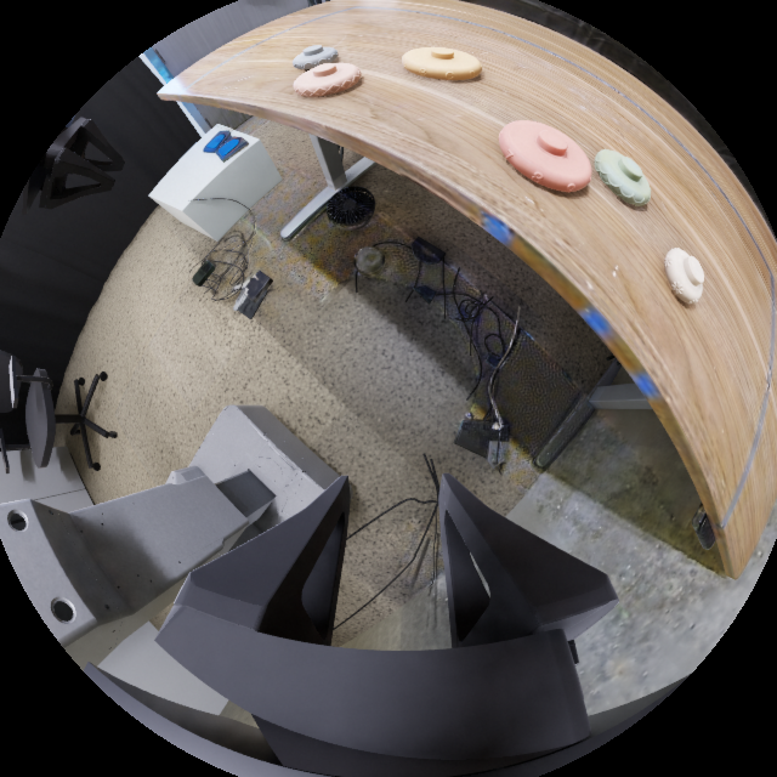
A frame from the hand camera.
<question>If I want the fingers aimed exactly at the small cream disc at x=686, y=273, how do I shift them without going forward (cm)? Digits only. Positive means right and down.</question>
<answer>24.9, -11.7</answer>
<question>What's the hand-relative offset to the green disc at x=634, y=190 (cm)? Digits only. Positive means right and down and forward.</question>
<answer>21.3, -18.6, 11.9</answer>
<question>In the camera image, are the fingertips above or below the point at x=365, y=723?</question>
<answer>Above.</answer>
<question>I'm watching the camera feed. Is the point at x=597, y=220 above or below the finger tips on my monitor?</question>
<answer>Above.</answer>
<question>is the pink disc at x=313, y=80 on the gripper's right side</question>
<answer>No.</answer>
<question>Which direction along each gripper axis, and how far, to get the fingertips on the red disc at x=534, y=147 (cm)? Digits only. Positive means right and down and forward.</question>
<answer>11.0, -19.7, 12.8</answer>
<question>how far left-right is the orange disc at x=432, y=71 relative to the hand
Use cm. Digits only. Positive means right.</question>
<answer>4.0</answer>
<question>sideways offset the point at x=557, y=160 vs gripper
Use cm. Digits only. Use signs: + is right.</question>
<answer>12.8</answer>
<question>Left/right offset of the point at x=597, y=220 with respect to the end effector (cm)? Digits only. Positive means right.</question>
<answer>16.5</answer>
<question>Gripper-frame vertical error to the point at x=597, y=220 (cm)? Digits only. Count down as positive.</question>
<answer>-14.3</answer>
